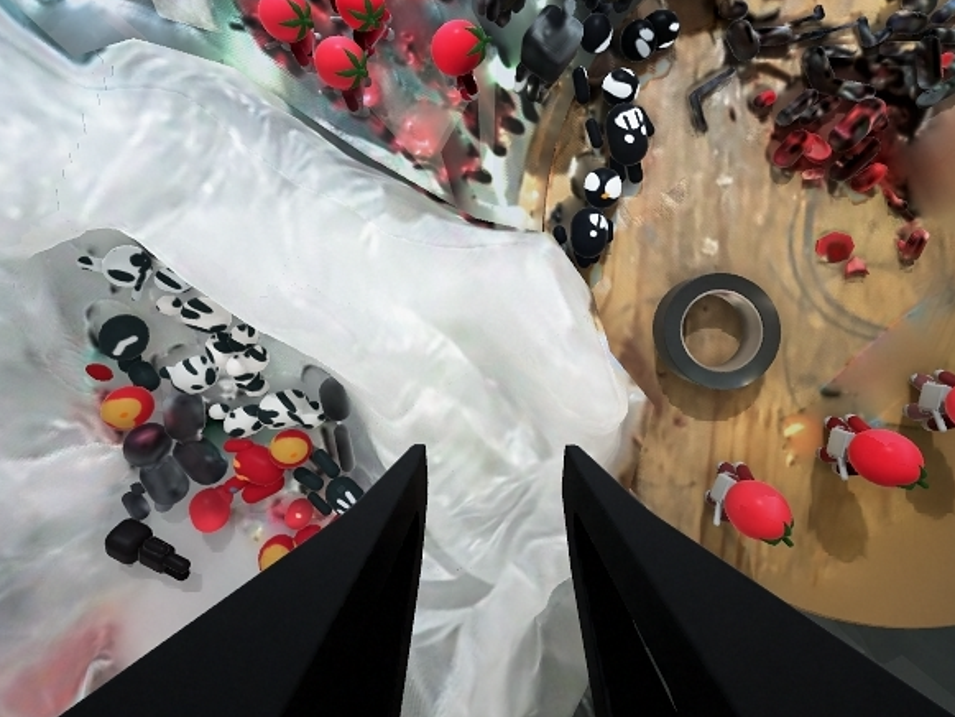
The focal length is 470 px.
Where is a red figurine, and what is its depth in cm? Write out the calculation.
Pixel: (342, 58)
Edge pixels: (337, 36), (348, 109)
Span in the image = √((348 − 337)² + (109 − 36)²) = 74 px
Actual span ≈ 4.0 cm
Distance = focal length × actual span / span in the image = 470 × 4.0 / 74 = 25.4 cm
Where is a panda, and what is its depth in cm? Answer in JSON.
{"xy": [138, 265], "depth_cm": 27.0}
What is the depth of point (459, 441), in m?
0.246
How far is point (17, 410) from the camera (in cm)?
24.4
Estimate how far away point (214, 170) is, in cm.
24.6
